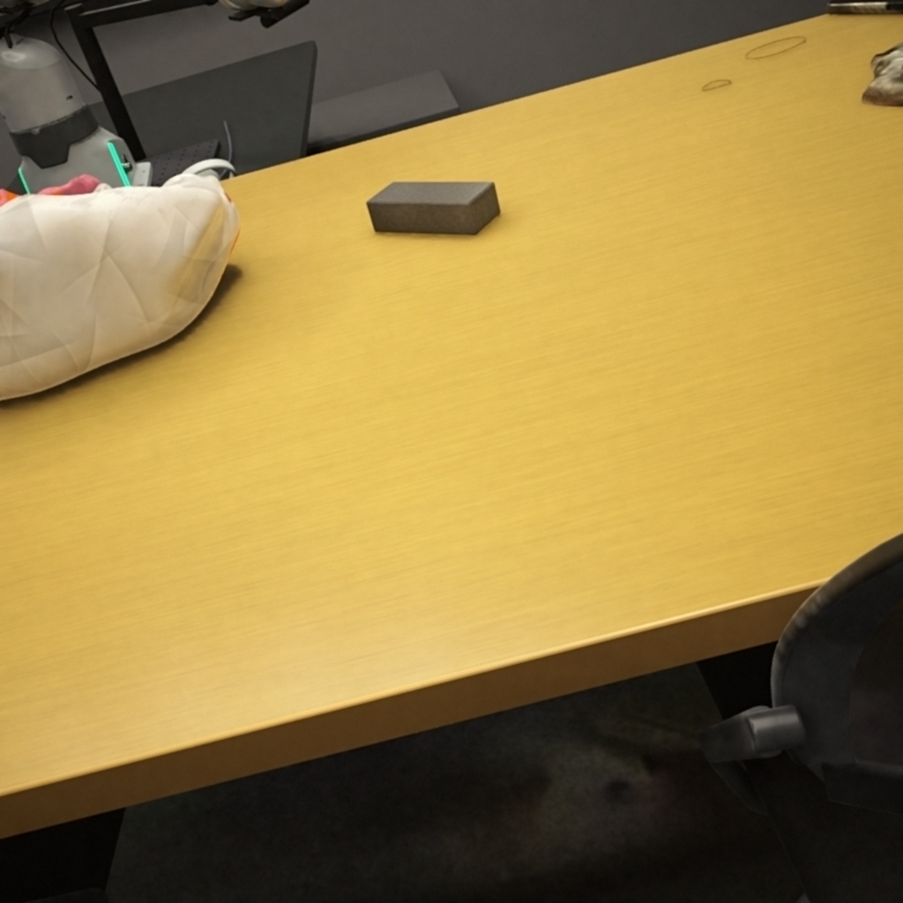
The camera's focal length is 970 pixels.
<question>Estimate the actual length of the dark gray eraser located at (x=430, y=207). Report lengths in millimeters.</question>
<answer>129</answer>
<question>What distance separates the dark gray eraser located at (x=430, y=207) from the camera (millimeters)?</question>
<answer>897</answer>
